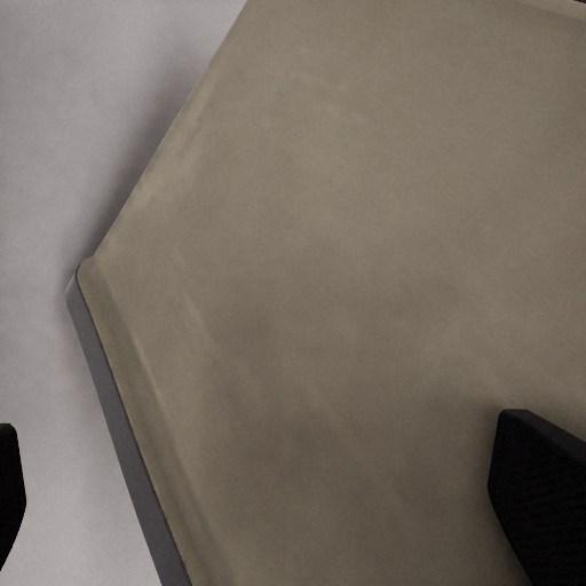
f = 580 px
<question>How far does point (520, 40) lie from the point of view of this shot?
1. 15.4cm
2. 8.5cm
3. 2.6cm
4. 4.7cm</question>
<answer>1.</answer>
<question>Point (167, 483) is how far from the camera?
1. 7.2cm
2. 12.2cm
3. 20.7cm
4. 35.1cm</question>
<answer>3.</answer>
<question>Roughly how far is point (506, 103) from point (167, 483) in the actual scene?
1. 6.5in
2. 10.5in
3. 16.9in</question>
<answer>1.</answer>
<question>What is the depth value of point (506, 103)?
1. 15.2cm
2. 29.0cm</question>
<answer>1.</answer>
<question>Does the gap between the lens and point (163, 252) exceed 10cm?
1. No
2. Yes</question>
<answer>2.</answer>
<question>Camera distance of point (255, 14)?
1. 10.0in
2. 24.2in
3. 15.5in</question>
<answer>1.</answer>
